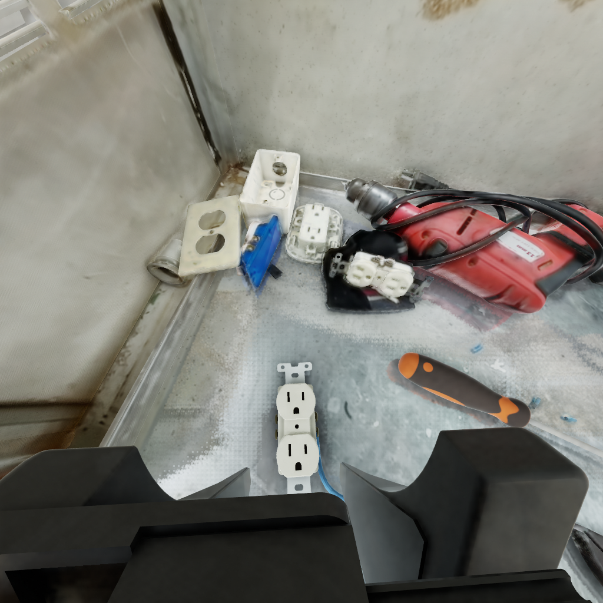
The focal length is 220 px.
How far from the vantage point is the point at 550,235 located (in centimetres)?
25.6

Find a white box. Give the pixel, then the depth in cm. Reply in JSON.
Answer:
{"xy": [266, 199], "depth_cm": 33.1}

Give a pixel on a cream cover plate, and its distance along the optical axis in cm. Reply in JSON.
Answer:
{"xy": [214, 261], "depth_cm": 24.9}

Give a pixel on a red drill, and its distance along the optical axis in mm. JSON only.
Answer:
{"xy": [524, 265], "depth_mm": 227}

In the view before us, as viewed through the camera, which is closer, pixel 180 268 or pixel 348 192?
pixel 180 268

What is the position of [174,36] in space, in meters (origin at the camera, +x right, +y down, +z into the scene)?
(-0.127, -0.265, 0.225)

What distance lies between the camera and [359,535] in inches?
3.93

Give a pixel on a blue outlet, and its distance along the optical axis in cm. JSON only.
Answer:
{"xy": [260, 237], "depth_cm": 26.0}

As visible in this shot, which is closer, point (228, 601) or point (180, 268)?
point (228, 601)

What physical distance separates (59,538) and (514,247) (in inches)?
13.21

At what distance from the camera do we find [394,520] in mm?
66

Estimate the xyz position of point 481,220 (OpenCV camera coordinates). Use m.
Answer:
(0.194, -0.087, 0.243)

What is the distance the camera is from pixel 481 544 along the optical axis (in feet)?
0.135

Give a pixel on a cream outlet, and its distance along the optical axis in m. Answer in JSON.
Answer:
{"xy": [379, 278], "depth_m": 0.250}

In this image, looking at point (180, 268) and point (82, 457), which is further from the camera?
point (180, 268)

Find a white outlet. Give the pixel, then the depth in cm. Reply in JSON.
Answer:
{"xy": [320, 235], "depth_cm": 28.0}

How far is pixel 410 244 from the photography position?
0.842ft

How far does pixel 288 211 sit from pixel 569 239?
1.063 ft

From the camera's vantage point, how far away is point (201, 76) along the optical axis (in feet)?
0.877

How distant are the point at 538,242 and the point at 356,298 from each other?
0.645 ft

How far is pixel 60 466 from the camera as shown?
40 millimetres

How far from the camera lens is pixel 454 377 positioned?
0.202m

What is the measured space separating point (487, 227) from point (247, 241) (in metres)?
0.261
